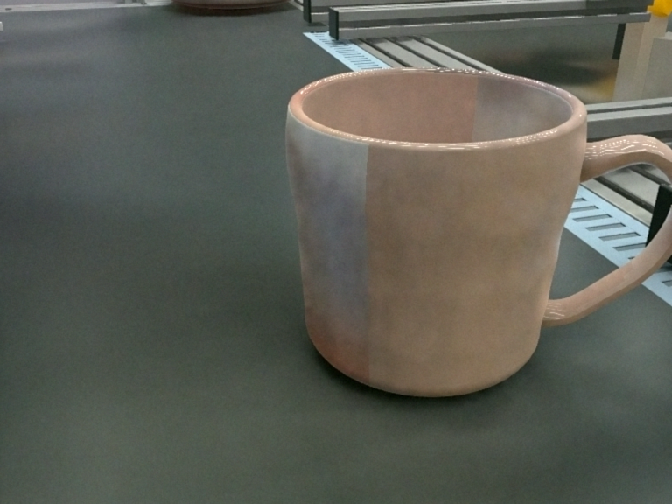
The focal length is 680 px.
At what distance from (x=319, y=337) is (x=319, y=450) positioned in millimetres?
40

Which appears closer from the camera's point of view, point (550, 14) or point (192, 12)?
point (550, 14)

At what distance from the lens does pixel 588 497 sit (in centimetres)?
18.4

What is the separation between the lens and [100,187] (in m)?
0.381

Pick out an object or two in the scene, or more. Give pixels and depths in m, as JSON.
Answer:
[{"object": "pink mug", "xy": [483, 197], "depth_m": 0.176}]

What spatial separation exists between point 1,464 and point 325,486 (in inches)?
3.67

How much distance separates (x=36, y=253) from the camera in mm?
311

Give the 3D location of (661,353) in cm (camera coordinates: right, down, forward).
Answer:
(11.5, 3.6, 24.1)

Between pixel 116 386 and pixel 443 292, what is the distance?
11.3 cm

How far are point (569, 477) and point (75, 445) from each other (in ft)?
0.467

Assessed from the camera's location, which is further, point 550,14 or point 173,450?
point 550,14

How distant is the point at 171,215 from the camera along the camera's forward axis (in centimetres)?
34.7

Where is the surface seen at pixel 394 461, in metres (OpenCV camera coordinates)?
(0.017, 0.060, 0.195)

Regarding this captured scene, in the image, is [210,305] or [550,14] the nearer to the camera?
[210,305]

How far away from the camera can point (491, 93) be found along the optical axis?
242 millimetres

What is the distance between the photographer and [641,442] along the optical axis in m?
0.202

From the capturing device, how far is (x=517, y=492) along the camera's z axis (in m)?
0.185

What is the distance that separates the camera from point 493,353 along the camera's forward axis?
0.679 feet
